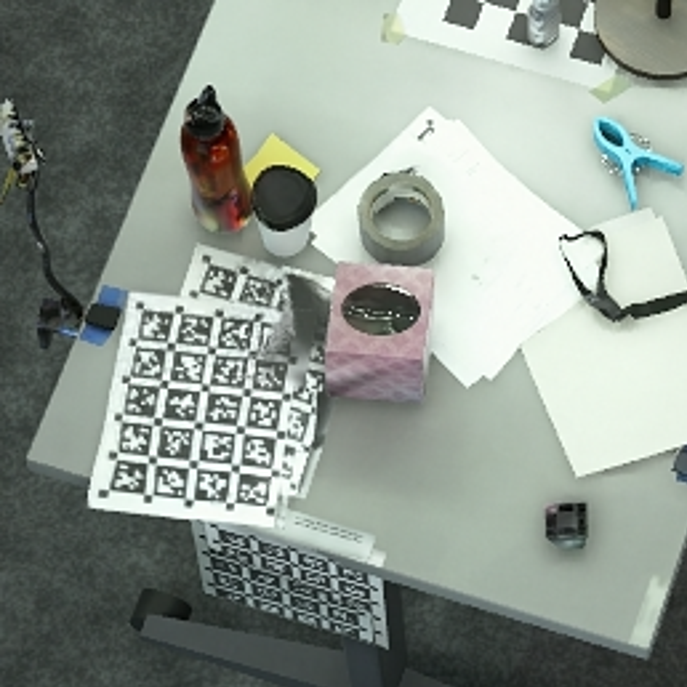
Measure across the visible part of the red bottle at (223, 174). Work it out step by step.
Actual span ≈ 6.6 cm
Edges: (189, 183), (244, 169)
Span in the image = √((244 − 189)² + (183 − 169)²) = 57 px
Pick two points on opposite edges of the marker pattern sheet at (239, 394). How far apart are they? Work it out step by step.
Actual span ≈ 25.9 cm
Edges: (115, 369), (332, 413)
Span in the image = √((332 − 115)² + (413 − 369)²) = 221 px
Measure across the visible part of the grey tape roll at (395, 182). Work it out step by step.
Actual span ≈ 10.3 cm
Edges: (356, 215), (444, 215)
Span in the image = 444 − 356 = 88 px
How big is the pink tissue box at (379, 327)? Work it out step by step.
Actual span ≈ 16.6 cm
Edges: (374, 399), (385, 263)
Span in the image = √((385 − 374)² + (399 − 263)²) = 136 px
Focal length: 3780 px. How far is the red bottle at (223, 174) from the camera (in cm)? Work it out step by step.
Depth = focal length × actual span ÷ span in the image = 3780 × 6.6 ÷ 57 = 437.7 cm
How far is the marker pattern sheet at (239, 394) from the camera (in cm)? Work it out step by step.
Depth = focal length × actual span ÷ span in the image = 3780 × 25.9 ÷ 221 = 443.0 cm
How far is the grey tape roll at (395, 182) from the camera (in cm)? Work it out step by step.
Depth = focal length × actual span ÷ span in the image = 3780 × 10.3 ÷ 88 = 442.4 cm
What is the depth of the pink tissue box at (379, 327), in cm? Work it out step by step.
Depth = focal length × actual span ÷ span in the image = 3780 × 16.6 ÷ 136 = 461.4 cm
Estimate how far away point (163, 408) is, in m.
4.374
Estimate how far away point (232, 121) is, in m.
4.529
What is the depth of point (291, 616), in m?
4.537
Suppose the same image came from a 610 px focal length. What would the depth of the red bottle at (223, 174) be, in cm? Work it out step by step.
Depth = focal length × actual span ÷ span in the image = 610 × 6.6 ÷ 57 = 70.6 cm
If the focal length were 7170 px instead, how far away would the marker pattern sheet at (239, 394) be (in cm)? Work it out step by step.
Depth = focal length × actual span ÷ span in the image = 7170 × 25.9 ÷ 221 = 840.3 cm
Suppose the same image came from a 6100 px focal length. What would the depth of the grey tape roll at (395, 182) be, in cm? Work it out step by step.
Depth = focal length × actual span ÷ span in the image = 6100 × 10.3 ÷ 88 = 714.0 cm
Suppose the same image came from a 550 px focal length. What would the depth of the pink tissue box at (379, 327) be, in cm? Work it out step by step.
Depth = focal length × actual span ÷ span in the image = 550 × 16.6 ÷ 136 = 67.1 cm
